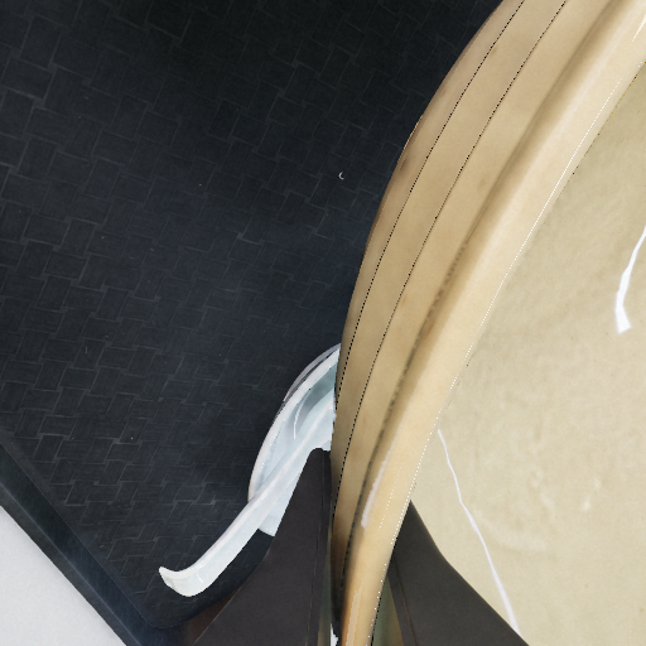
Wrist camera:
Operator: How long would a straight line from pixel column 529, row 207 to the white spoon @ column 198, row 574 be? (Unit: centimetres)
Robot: approximately 25.7 centimetres
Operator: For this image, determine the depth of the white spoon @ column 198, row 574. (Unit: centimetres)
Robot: approximately 28.6 centimetres
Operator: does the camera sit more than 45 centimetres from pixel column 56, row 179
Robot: no
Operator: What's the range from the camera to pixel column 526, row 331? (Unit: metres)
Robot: approximately 0.206 metres
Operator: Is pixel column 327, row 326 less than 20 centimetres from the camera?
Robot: no
